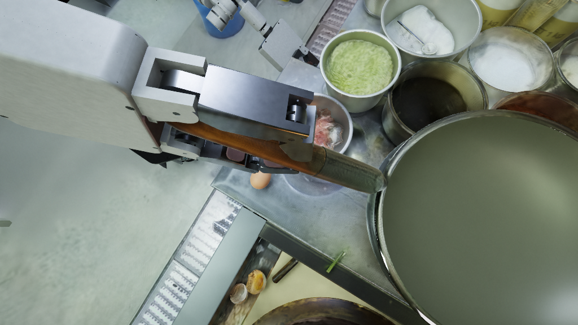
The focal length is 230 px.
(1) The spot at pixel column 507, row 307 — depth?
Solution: approximately 11.2 in
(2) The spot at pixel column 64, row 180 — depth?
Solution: approximately 57.7 in
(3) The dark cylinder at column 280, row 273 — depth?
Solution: approximately 19.3 in
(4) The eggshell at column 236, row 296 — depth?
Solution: approximately 19.9 in
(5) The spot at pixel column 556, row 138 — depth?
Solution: approximately 11.3 in
